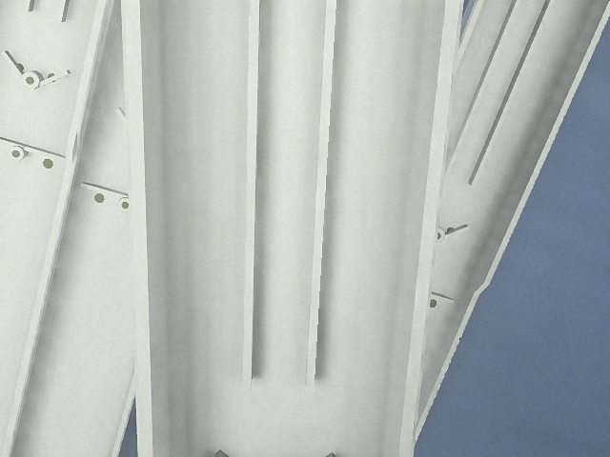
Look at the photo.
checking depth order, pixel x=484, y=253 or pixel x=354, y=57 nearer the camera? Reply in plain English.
Pixel x=354, y=57 is nearer.
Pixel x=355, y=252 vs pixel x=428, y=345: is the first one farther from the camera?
no
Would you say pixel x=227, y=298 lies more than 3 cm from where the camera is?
yes
